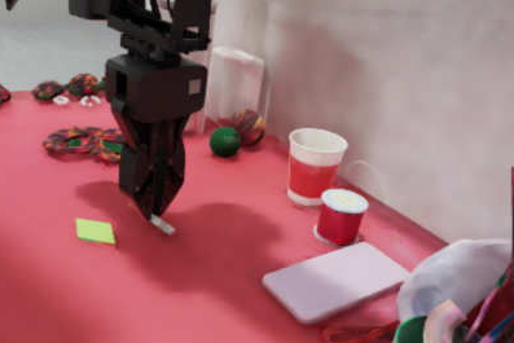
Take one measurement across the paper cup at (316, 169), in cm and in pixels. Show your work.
Physical span ~ 10.0 cm
Opposite edges: (315, 206), (319, 129)
Apparent span = sqrt((319 - 315)**2 + (206 - 129)**2) = 77 px
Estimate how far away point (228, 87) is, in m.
0.778
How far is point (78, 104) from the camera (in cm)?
84.4
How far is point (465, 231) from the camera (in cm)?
56.1
